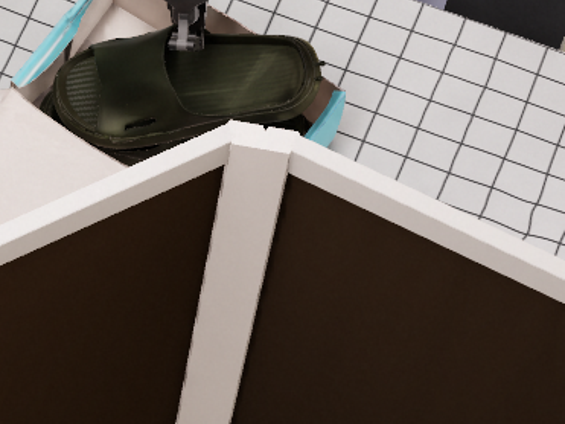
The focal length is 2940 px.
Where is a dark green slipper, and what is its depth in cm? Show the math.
Pixel: (248, 89)
Endpoints: (54, 105), (316, 56)
Size in pixels = sqrt((316 - 54)^2 + (105 - 56)^2) = 267 px
Physical size ≈ 27.7 cm
Depth = focal length * physical size / size in pixels = 2940 * 27.7 / 267 = 305.0 cm
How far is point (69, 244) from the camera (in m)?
1.97
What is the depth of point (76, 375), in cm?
216.6
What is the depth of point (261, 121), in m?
2.96
